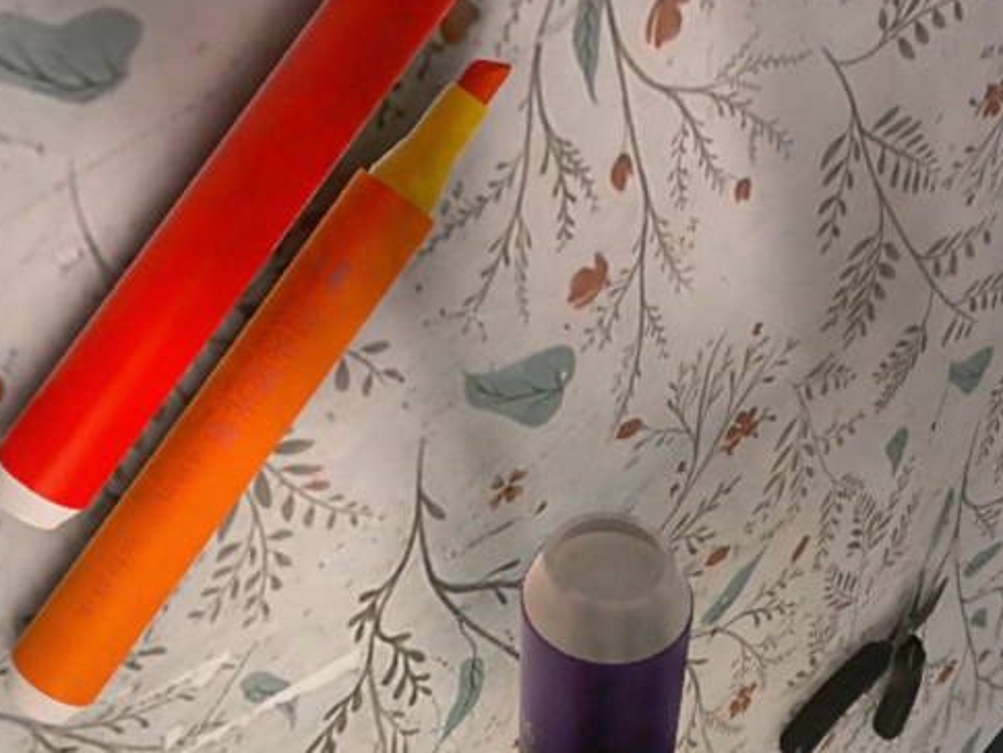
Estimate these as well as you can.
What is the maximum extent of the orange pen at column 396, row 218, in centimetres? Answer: That's around 12.2 cm.
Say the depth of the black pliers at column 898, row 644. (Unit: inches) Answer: Its depth is about 19.6 in.
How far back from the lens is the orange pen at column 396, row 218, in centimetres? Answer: Close to 19.7 cm.
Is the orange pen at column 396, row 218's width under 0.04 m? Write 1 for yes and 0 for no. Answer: 1
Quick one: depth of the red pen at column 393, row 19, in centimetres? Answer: Somewhere near 17.9 cm.
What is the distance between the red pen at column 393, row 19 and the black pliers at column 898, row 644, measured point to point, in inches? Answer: Estimated: 15.8 in.
